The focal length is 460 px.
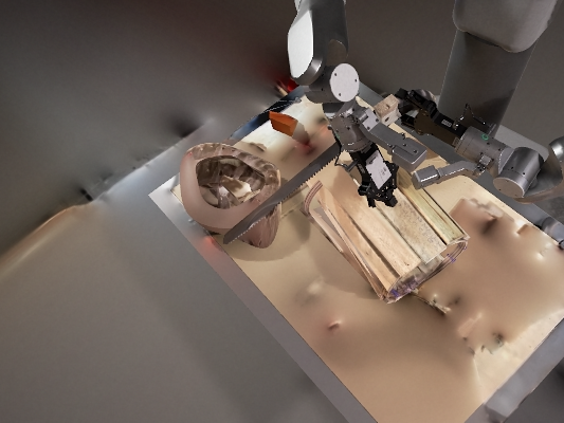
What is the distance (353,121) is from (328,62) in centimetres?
12.2

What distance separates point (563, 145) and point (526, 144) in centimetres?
78.8

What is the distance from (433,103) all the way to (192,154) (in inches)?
23.86

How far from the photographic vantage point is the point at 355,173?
90.9 cm

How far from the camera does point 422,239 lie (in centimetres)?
82.2

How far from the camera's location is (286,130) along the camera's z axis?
1223mm

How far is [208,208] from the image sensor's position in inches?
42.37

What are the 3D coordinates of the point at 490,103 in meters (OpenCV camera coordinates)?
(0.491, -0.256, 1.057)

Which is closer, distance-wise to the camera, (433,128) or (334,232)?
(433,128)

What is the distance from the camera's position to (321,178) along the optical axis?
947 millimetres

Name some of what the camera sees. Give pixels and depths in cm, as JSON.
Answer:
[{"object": "pruning saw", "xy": [277, 196], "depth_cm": 90.2}]

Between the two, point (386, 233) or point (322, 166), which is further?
point (322, 166)

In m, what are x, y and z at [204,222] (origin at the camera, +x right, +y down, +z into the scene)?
(-0.179, 0.026, 1.066)

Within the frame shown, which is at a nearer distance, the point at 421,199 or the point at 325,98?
the point at 325,98

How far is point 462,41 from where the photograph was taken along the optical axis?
97.5 cm

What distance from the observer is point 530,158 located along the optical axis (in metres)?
0.805

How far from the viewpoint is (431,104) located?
33.55 inches

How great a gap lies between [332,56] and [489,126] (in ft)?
1.124
